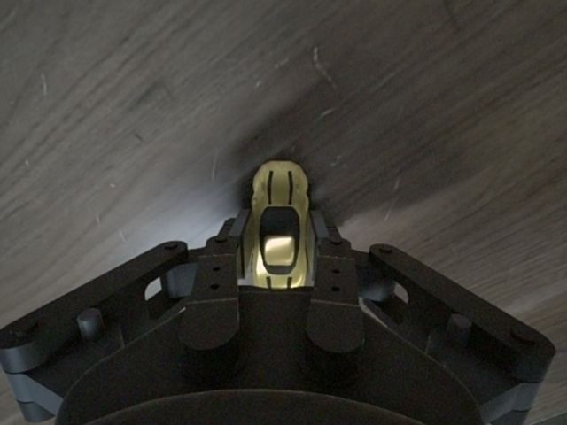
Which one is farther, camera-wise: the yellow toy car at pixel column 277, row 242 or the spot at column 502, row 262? I think the spot at column 502, row 262.
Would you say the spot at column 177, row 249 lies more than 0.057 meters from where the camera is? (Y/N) Y.
